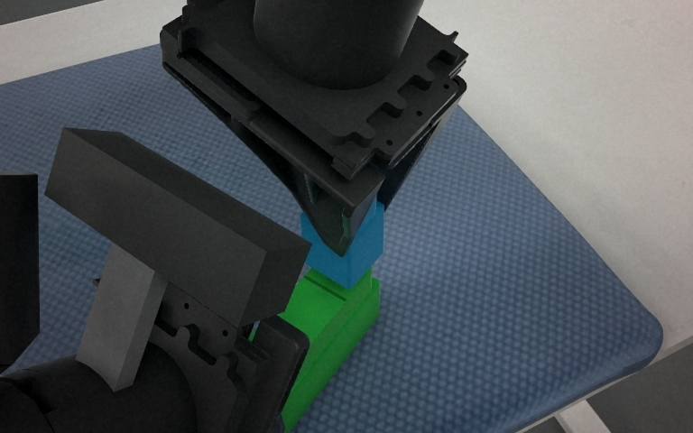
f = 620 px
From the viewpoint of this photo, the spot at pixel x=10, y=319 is 16.0cm away.
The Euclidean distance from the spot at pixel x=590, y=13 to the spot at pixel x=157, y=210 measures 60.4cm.
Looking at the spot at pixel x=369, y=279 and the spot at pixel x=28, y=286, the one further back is the spot at pixel x=369, y=279.
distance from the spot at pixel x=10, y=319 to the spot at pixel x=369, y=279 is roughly 21.9cm
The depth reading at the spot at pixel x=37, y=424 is 17.9cm.
